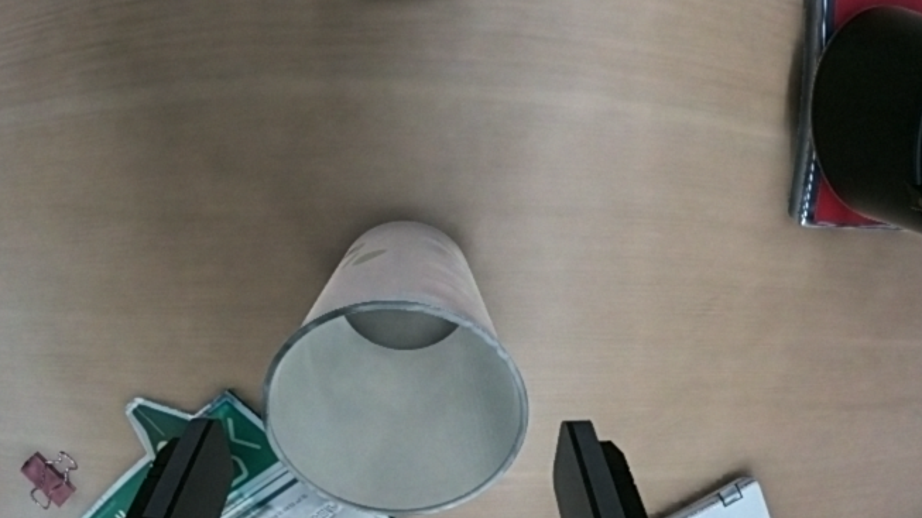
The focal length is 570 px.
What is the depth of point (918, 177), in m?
0.14
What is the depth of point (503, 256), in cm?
22.9
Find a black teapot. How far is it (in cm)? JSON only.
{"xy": [857, 133], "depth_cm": 15.6}
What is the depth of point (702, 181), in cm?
21.1
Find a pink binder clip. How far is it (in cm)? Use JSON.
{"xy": [58, 493], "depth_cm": 29.3}
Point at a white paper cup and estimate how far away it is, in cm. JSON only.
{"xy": [353, 381], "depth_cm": 21.4}
